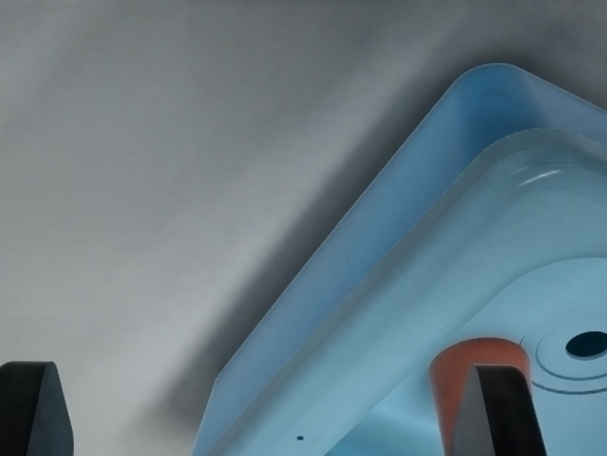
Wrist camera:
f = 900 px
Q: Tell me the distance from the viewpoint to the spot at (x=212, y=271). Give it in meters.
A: 0.385 m
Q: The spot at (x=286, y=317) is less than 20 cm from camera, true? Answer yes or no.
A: No
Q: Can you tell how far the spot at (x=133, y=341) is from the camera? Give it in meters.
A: 0.416 m
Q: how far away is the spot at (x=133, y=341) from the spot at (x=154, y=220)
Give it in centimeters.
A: 7.9 cm
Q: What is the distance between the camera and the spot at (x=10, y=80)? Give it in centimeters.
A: 31.6 cm
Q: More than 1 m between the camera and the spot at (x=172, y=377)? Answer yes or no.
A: No
